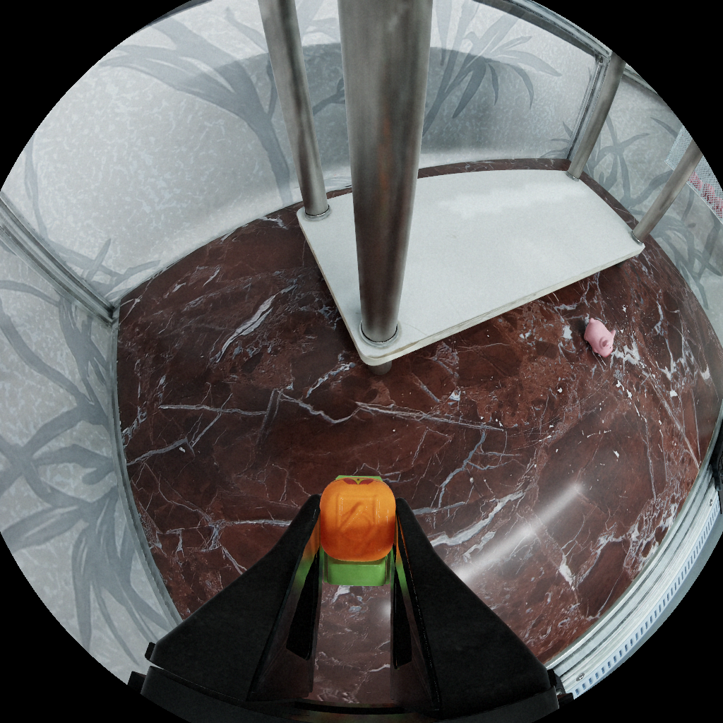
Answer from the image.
Give the depth of the surface at (399,536) relative to the camera. In centimetres, please.
6.7 centimetres

closest to cam between the pink toy pig near (593,331) and the green toy car near (352,505)?
The green toy car

Which of the surface at (366,256) and the surface at (152,553) is at the greater distance from the camera?
The surface at (152,553)

